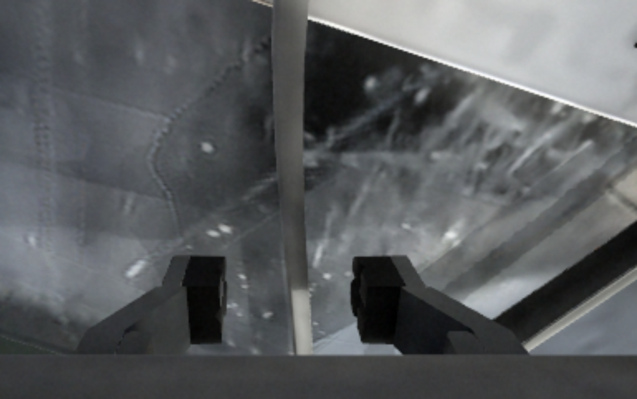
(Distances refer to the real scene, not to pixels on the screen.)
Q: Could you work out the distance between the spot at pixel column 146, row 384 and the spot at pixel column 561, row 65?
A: Looks like 11.4cm.
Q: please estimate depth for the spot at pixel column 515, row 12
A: 9.8cm, roughly.
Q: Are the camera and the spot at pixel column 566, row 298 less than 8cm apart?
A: no
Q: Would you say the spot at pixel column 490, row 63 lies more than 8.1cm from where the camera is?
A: yes
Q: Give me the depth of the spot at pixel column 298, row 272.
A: The spot at pixel column 298, row 272 sits about 11.8cm away.
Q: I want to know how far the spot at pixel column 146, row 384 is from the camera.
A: That's 6.1cm.
